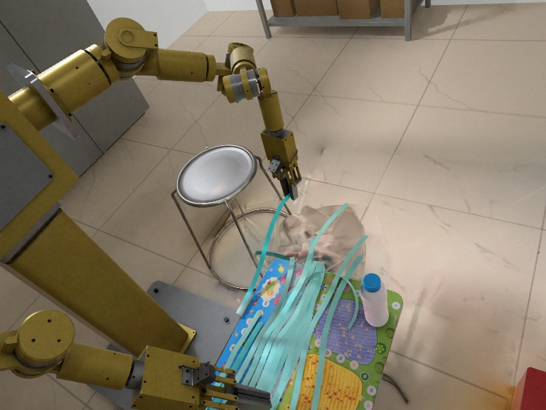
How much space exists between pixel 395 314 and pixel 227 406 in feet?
1.781

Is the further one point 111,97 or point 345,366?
point 111,97

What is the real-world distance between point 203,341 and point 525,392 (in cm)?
96.6

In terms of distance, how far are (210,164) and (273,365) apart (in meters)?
0.686

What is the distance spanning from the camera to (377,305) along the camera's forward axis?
909 mm

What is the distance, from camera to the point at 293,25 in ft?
8.799

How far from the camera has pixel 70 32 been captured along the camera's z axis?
204.5 centimetres

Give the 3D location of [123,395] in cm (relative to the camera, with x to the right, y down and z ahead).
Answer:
(-51.2, 65.1, 135.1)

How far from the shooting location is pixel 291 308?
109.8 cm

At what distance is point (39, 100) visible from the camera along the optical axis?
0.846m

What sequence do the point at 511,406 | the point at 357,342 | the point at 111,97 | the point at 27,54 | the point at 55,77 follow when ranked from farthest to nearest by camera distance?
1. the point at 111,97
2. the point at 27,54
3. the point at 511,406
4. the point at 357,342
5. the point at 55,77

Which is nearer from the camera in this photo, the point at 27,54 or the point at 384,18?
the point at 27,54

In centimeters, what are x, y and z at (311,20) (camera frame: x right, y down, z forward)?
(25.7, -121.8, 261.7)

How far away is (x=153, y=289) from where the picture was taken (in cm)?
161.4

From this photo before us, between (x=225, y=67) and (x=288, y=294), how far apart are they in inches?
26.61

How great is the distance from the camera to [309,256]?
3.884 feet

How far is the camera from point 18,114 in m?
0.785
